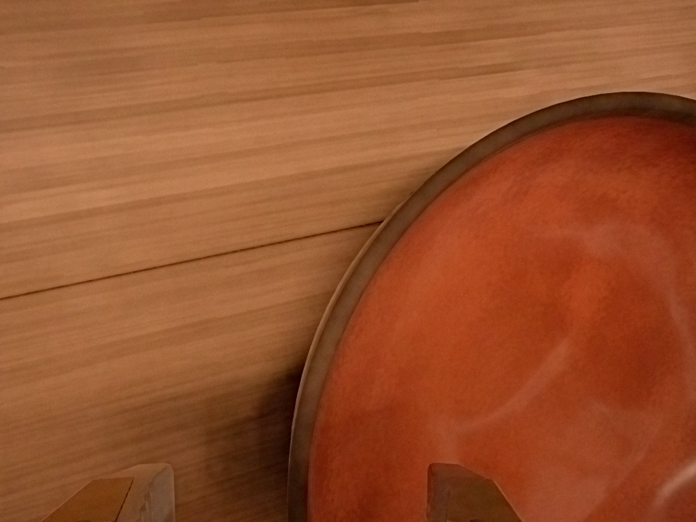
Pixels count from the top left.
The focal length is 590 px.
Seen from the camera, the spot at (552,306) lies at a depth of 211 millimetres.
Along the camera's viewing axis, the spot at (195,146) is 171 millimetres out.
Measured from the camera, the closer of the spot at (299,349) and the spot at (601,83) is the spot at (299,349).
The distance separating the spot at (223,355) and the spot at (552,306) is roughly 117 millimetres.
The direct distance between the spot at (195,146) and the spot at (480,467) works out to 145 millimetres.
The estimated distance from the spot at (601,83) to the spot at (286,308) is 144 millimetres.
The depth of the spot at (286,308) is 187 millimetres.
